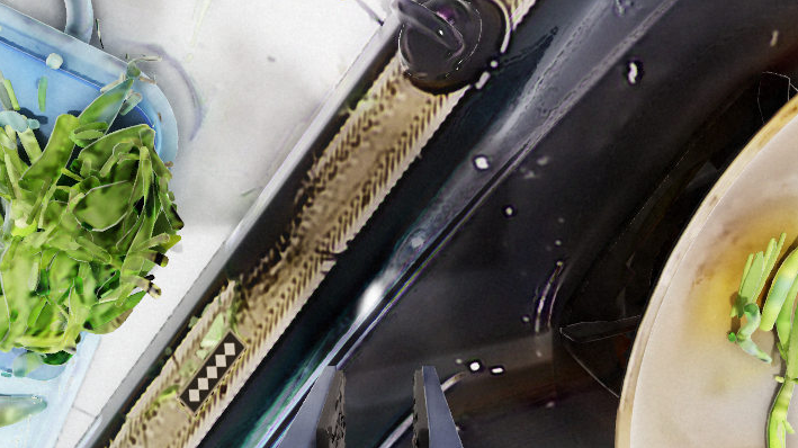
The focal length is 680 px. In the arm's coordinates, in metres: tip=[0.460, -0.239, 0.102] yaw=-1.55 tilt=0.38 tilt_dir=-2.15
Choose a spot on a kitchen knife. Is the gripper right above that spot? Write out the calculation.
Kitchen knife: pixel (7, 412)
Where the gripper would land: (287, 248)
Error right in the picture ≈ -0.160 m
Error up in the picture ≈ -0.105 m
Picture right, in the arm's axes = (cos(yaw), sin(yaw)) = (cos(-1.55), sin(-1.55)) = (0.021, -1.000)
Picture up, in the arm's axes = (-sin(yaw), cos(yaw)) = (1.000, 0.021)
Move = error right × picture right + error up × picture up = -0.160 × (0.021, -1.000) + (-0.105) × (1.000, 0.021) = (-0.108, 0.158) m
Target = tip + move = (0.460, -0.239) + (-0.108, 0.158) = (0.352, -0.081) m
Length of the move = √((-0.108)² + 0.158²) = 0.191 m
Lined up (within 0.02 m)? 0.191 ≥ 0.02, so no
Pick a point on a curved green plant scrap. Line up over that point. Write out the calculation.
Curved green plant scrap: pixel (749, 308)
Where the gripper would land: (287, 248)
Error right in the picture ≈ 0.225 m
Error up in the picture ≈ -0.028 m
Picture right, in the arm's axes = (cos(yaw), sin(yaw)) = (cos(-1.55), sin(-1.55)) = (0.021, -1.000)
Picture up, in the arm's axes = (-sin(yaw), cos(yaw)) = (1.000, 0.021)
Move = error right × picture right + error up × picture up = 0.225 × (0.021, -1.000) + (-0.028) × (1.000, 0.021) = (-0.023, -0.226) m
Target = tip + move = (0.460, -0.239) + (-0.023, -0.226) = (0.437, -0.465) m
Length of the move = √((-0.023)² + (-0.226)²) = 0.227 m
Already lined up (within 0.02 m)? 0.227 ≥ 0.02, so no
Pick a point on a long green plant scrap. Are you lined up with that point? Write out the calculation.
Long green plant scrap: pixel (777, 297)
Where the gripper would land: (287, 248)
Error right in the picture ≈ 0.253 m
Error up in the picture ≈ -0.029 m
Picture right, in the arm's axes = (cos(yaw), sin(yaw)) = (cos(-1.55), sin(-1.55)) = (0.021, -1.000)
Picture up, in the arm's axes = (-sin(yaw), cos(yaw)) = (1.000, 0.021)
Move = error right × picture right + error up × picture up = 0.253 × (0.021, -1.000) + (-0.029) × (1.000, 0.021) = (-0.024, -0.254) m
Target = tip + move = (0.460, -0.239) + (-0.024, -0.254) = (0.436, -0.493) m
Length of the move = √((-0.024)² + (-0.254)²) = 0.255 m
Lined up (within 0.02 m)? 0.255 ≥ 0.02, so no
